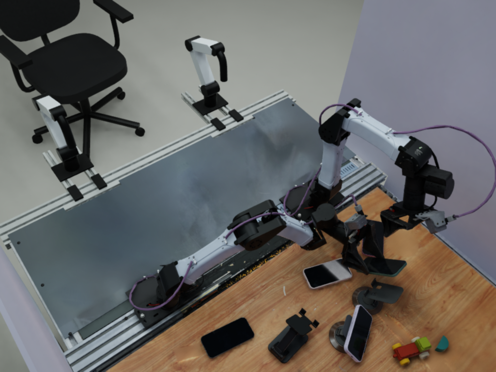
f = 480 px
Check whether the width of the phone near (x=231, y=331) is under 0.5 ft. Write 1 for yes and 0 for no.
1
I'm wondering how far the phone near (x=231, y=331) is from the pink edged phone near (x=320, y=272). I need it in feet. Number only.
1.1
